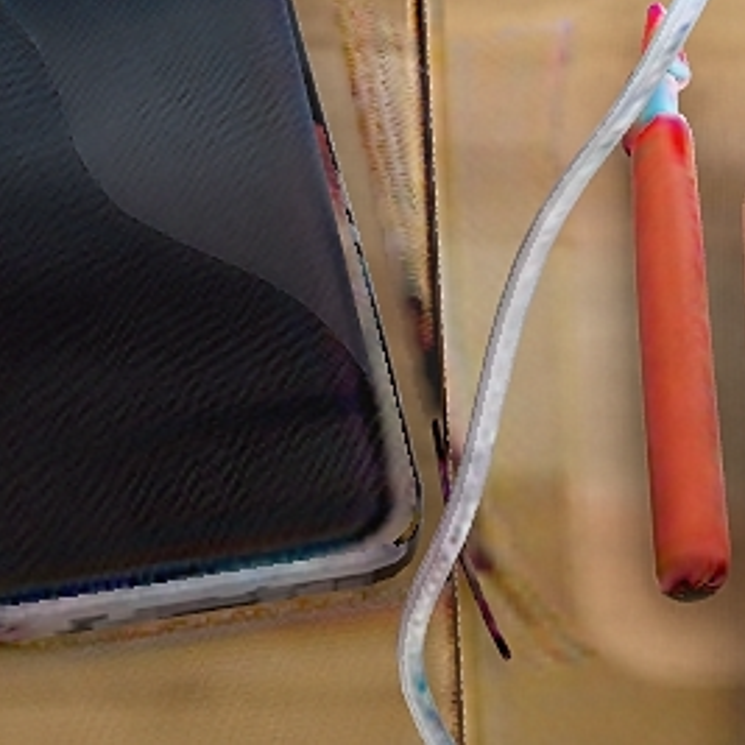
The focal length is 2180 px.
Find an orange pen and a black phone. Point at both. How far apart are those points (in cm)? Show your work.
Orange pen: pixel (682, 369), depth ≈ 36.7 cm
Black phone: pixel (132, 299), depth ≈ 37.0 cm
Difference in the image plane ≈ 9.4 cm
Depth difference = 37.0 - 36.7 = 0.3 cm
Straight-line distance = √(difference in the image plane² + depth difference²) = √(9.4² + 0.3²) = 9.4 cm
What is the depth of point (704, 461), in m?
0.357
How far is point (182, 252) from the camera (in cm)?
37.7
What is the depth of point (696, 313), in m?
0.374
